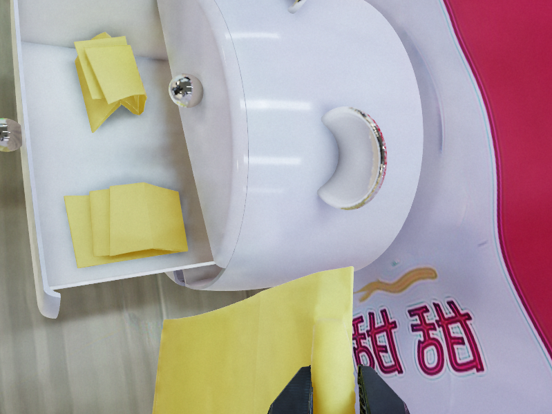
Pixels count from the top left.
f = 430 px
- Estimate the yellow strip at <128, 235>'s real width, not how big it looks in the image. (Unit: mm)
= 56
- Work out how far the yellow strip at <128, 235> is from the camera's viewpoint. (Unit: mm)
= 310
